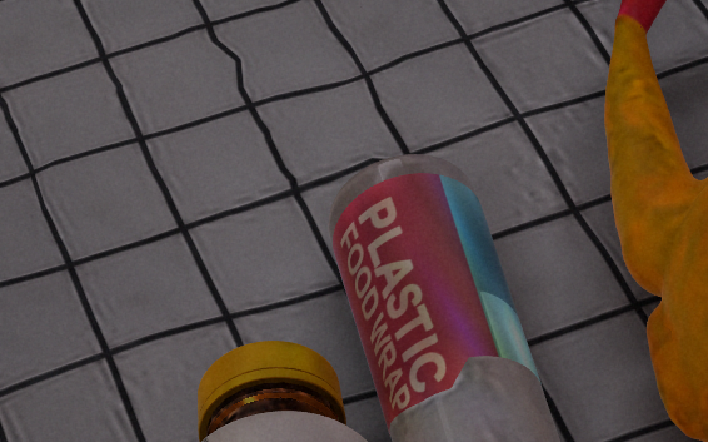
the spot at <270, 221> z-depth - 904mm
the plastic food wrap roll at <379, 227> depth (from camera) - 832mm
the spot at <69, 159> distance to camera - 937mm
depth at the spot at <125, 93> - 959mm
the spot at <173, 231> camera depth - 906mm
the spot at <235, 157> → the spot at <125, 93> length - 54mm
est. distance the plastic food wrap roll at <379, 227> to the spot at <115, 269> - 106mm
